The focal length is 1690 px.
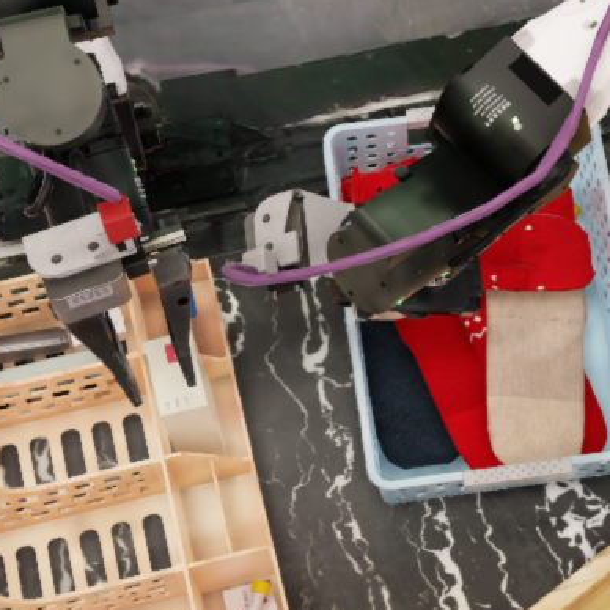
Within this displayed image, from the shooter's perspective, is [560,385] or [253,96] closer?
[560,385]

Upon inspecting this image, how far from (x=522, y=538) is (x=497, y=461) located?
0.199 feet

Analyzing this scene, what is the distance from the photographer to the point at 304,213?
3.607 ft

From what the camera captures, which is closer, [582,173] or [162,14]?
[582,173]

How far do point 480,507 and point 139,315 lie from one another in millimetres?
297

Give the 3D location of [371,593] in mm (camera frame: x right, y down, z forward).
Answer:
(50, 214, 1251)

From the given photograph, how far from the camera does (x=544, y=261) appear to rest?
1294 mm

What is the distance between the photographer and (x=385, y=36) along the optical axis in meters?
1.419

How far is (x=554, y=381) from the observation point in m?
1.269

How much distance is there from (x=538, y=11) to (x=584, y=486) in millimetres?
413

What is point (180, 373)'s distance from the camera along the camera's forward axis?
3.862ft

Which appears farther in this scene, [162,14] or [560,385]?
[162,14]

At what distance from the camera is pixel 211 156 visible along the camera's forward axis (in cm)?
137.6

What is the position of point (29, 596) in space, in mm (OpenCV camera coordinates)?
(-205, 217, 1265)

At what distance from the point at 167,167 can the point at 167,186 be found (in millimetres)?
17

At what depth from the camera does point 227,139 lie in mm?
1381

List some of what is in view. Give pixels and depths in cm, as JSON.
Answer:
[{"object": "red sock", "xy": [595, 411], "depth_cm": 128.0}, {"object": "orange plastic organizer", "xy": [197, 532], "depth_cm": 127.1}]

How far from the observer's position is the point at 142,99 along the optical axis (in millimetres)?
1417
